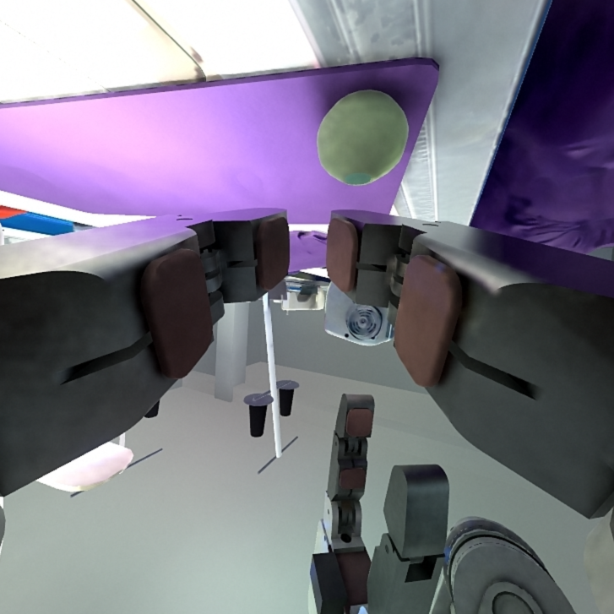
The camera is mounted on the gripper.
Tell me how far into the scene the pale green ball seen at (351, 131) sits, measured from the camera. Reply in plain English.
Maybe 107 millimeters.
How much is the distance from the pale green ball seen at (351, 131) to the white thread stand pole seen at (267, 314)? Reply in plain English.
Approximately 707 millimeters.
Less than 2000 millimeters from the camera: is that where the white thread stand pole seen at (267, 314) is?
Yep.
Is point (90, 203) further away from the camera than point (278, 150)?
Yep.
